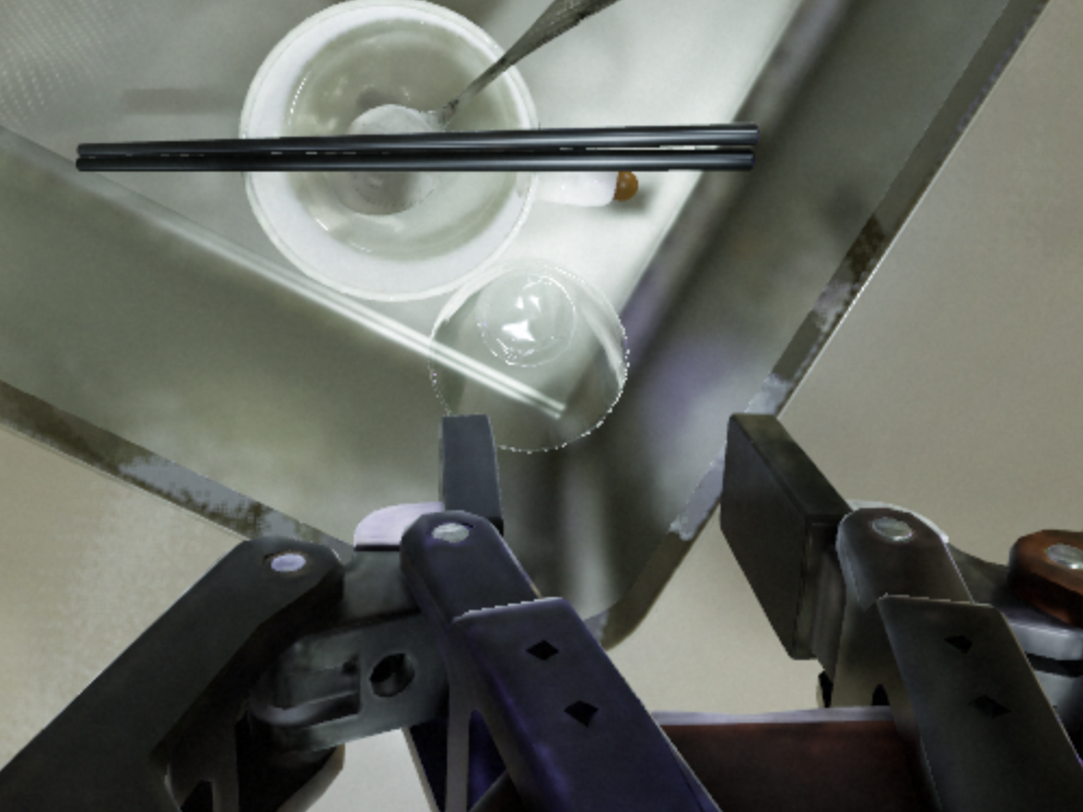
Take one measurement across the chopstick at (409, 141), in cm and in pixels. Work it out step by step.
Actual size ≈ 24.1 cm
Edge pixels: (76, 148), (759, 134)
Size in pixels = √((759 - 76)² + (148 - 134)²) = 683 px
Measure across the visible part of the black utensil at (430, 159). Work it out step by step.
Actual size ≈ 24.1 cm
Edge pixels: (76, 159), (754, 159)
Size in pixels = 754 - 76 = 678 px
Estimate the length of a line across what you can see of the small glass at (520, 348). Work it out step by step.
Actual size ≈ 7.6 cm
Edge pixels: (449, 297), (609, 411)
Size in pixels = √((609 - 449)² + (411 - 297)²) = 196 px
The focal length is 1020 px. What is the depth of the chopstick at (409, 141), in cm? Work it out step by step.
Distance from the camera = focal length · actual size / size in pixels = 1020 · 24.1 / 683 = 36.0 cm
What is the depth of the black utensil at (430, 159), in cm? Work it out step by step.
Distance from the camera = focal length · actual size / size in pixels = 1020 · 24.1 / 678 = 36.3 cm
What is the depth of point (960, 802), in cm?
7.5
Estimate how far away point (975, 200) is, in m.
0.26
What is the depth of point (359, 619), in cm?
11.2
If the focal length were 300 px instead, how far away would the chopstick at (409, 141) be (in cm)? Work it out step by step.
Distance from the camera = focal length · actual size / size in pixels = 300 · 24.1 / 683 = 10.6 cm
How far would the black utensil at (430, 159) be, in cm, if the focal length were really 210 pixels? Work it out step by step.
Distance from the camera = focal length · actual size / size in pixels = 210 · 24.1 / 678 = 7.5 cm
